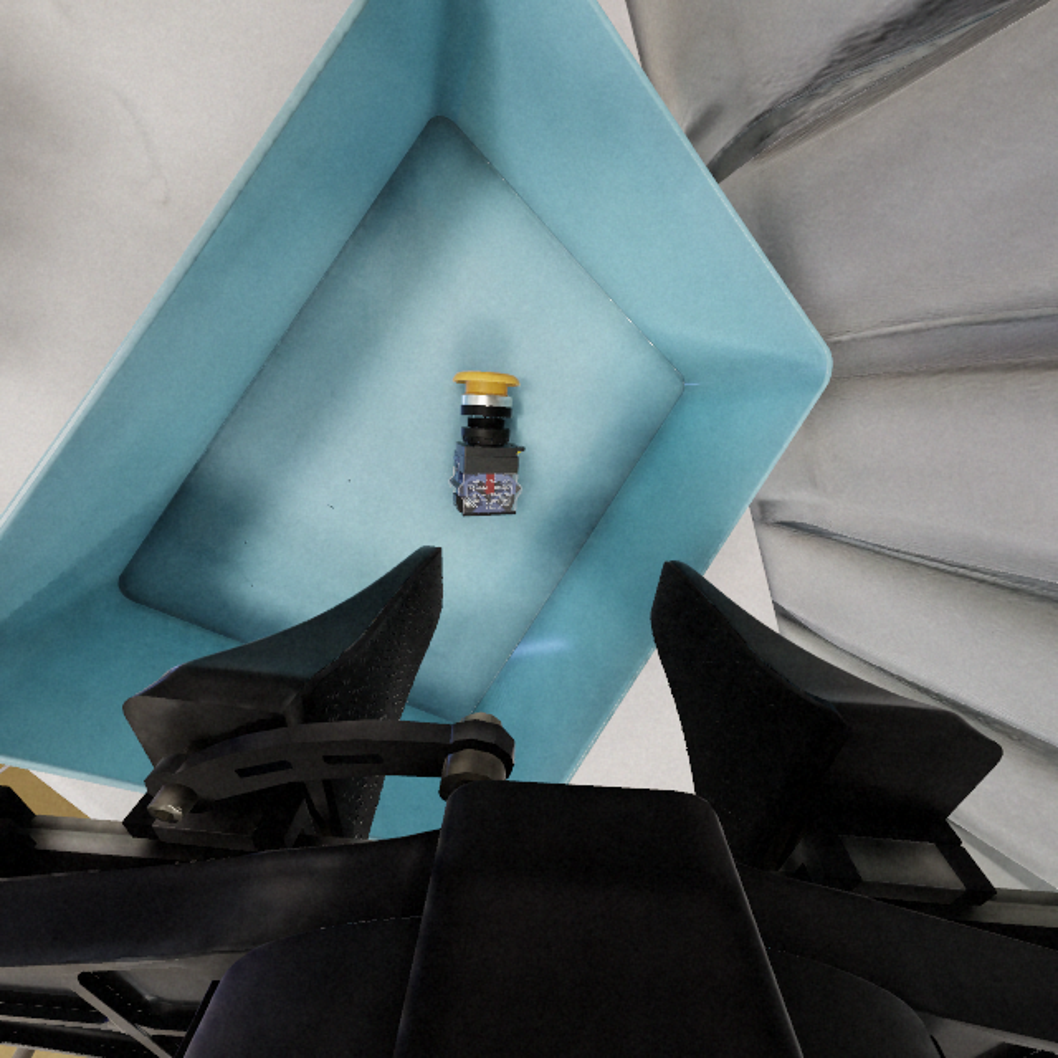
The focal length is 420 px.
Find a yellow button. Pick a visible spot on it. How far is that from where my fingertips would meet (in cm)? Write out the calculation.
Where the fingertips would meet: at (553, 576), depth ≈ 12.5 cm
Yellow button: at (483, 481), depth ≈ 23.6 cm
Forward = object depth − fingertip depth = 23.6 − 12.5 = 11.1 cm
Right of the fingertips ≈ -3.3 cm
Down from the fingertips ≈ -4.1 cm
Straight-line distance = √(forward² + right² + down²) = √(11.1² + (-3.3)² + (-4.1)²) = 12.3 cm
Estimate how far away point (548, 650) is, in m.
0.273
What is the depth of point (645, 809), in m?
0.030
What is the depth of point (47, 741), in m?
0.139
